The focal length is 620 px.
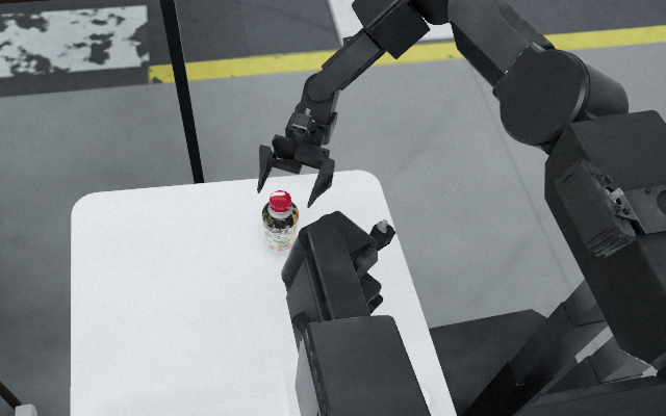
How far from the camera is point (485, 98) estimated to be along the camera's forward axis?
249.7cm

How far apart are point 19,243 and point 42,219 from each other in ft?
0.34

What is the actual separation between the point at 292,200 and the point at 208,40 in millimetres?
1570

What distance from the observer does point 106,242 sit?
1141 millimetres

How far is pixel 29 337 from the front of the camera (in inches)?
71.21

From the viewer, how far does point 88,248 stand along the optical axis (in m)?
1.13

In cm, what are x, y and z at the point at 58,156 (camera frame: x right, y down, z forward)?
(-96.4, -18.1, 218.2)

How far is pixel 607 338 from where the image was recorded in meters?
1.94

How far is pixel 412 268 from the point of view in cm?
203.0

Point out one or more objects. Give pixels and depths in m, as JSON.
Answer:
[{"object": "red capped bottle", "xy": [281, 235], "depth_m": 1.099}]

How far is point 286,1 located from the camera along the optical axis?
2.75 metres

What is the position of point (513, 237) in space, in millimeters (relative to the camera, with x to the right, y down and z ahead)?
(619, 102, 2128)

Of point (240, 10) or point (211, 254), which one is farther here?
point (240, 10)

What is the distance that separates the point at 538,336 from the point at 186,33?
2.01m

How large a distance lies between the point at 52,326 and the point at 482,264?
1352 millimetres

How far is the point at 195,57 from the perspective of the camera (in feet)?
8.22

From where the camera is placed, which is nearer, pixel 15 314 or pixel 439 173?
pixel 15 314

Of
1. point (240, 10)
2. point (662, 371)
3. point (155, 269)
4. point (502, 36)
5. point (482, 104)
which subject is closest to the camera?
point (662, 371)
